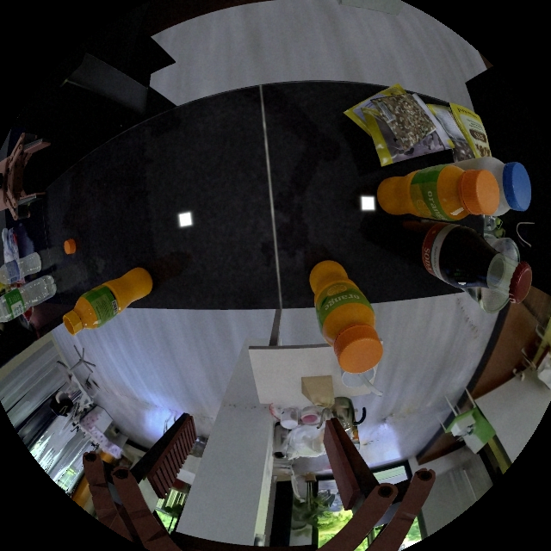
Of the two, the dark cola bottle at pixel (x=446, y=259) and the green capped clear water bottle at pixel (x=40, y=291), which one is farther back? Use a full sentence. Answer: Of the pair the dark cola bottle at pixel (x=446, y=259) and the green capped clear water bottle at pixel (x=40, y=291), the one farther out is the green capped clear water bottle.
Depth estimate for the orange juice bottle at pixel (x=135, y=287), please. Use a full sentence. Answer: Seen from the camera, the orange juice bottle at pixel (x=135, y=287) lies at a depth of 26 centimeters.
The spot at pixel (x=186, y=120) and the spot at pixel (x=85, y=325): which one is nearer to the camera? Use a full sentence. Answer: Between the spot at pixel (x=186, y=120) and the spot at pixel (x=85, y=325), the lens is nearest to the spot at pixel (x=85, y=325).
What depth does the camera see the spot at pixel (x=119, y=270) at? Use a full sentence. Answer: The camera sees the spot at pixel (x=119, y=270) at a depth of 30 centimeters.
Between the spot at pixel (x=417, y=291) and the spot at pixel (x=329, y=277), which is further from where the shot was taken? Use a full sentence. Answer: Comparing how far the spot at pixel (x=329, y=277) and the spot at pixel (x=417, y=291) are from the camera, the farther is the spot at pixel (x=417, y=291).
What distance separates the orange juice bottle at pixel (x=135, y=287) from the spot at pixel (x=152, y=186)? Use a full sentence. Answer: The direct distance between the orange juice bottle at pixel (x=135, y=287) and the spot at pixel (x=152, y=186) works out to 15 centimeters.
